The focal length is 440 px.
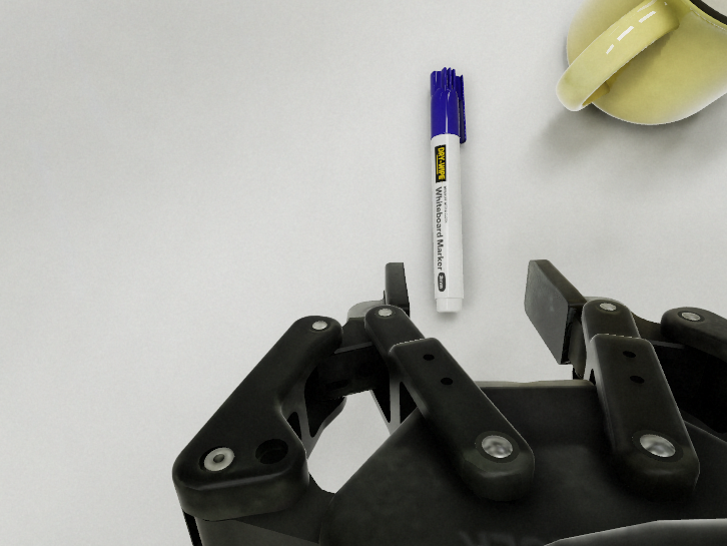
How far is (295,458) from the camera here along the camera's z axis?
79mm

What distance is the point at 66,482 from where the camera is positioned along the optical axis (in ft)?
0.76

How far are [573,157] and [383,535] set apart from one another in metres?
0.24

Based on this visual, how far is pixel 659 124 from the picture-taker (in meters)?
0.25

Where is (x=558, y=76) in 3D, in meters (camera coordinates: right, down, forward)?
(0.111, -0.112, 0.254)

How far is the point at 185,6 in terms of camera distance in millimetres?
261

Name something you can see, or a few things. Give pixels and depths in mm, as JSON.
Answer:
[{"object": "white marker", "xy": [442, 199], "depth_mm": 231}]

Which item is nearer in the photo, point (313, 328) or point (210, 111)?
point (313, 328)

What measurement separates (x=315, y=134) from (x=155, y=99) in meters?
0.10

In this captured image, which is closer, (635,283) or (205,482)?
(205,482)

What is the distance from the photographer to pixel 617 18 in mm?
202

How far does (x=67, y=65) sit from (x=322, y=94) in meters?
0.15

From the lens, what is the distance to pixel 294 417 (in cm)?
10.5

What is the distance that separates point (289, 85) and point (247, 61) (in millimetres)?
29

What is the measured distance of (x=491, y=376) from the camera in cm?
23.6

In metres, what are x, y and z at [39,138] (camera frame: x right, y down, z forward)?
(-0.187, -0.077, 0.253)

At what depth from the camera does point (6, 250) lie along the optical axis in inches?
9.69

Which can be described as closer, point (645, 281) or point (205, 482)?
point (205, 482)
